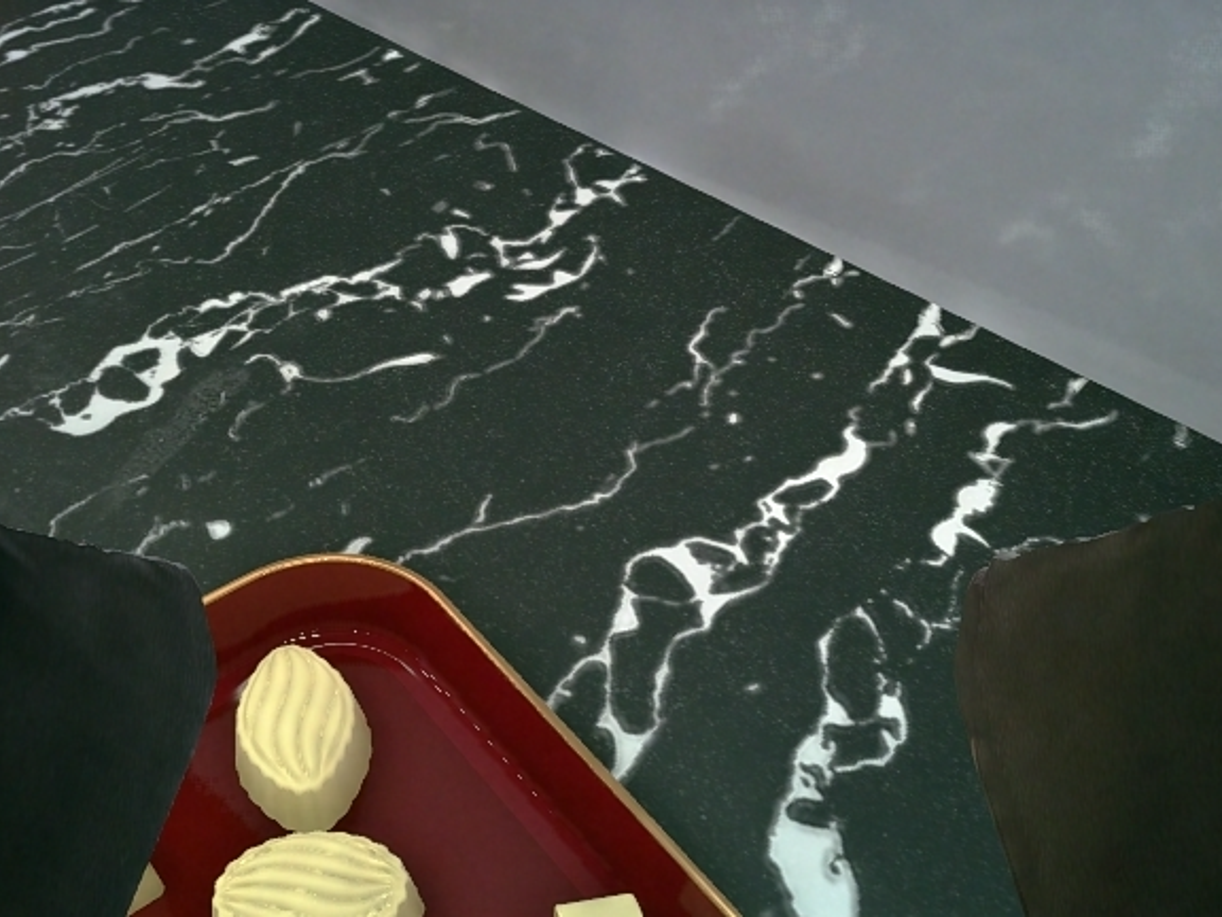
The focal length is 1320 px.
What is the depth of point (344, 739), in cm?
25.4
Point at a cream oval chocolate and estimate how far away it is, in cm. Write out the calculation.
Position in the image: (289, 777)
Edges: (236, 739), (371, 739)
Span in pixels = 371 - 236 = 135 px
True span ≈ 2.6 cm
Distance = focal length × true span / span in pixels = 1320 × 2.6 / 135 = 25.4 cm
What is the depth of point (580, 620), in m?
0.297
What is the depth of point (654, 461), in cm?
33.4
